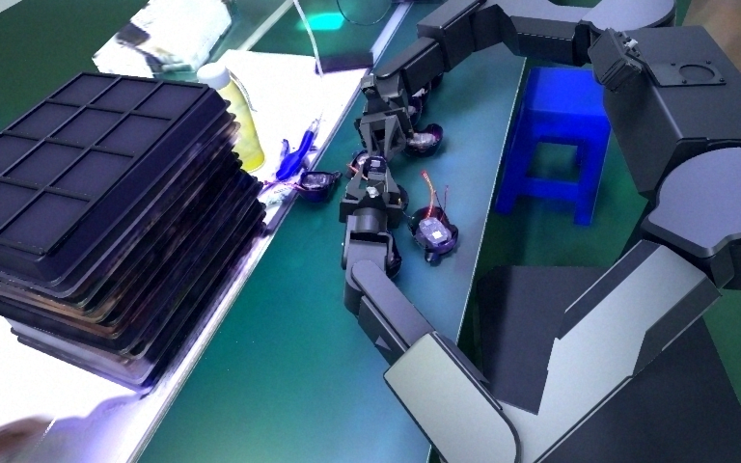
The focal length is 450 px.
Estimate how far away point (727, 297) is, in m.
1.527
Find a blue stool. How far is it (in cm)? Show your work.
Position in the image: (561, 95)
Edges: (545, 197), (573, 68)
Apparent span = √((573 − 545)² + (197 − 68)²) = 132 px
True span ≈ 48.3 cm
Depth = focal length × true span / apparent span = 450 × 48.3 / 132 = 164.7 cm
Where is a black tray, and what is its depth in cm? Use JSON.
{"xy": [79, 197], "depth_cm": 53.4}
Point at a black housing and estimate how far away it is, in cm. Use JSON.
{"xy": [416, 233], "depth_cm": 84.6}
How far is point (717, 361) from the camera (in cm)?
115.2
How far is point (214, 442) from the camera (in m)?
0.653
